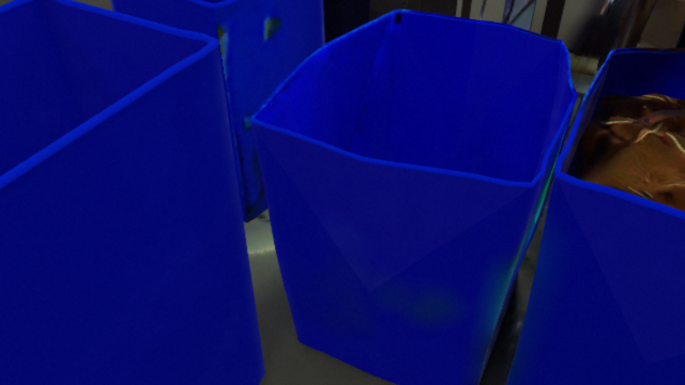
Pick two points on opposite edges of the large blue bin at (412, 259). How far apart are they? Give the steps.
Actual size ≈ 99.3 cm
Edges: (338, 359), (441, 15)
Size in pixels = √((441 - 338)² + (359 - 15)²) = 359 px
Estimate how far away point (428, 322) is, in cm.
133.9
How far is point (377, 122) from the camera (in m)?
1.748
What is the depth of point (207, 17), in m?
1.649
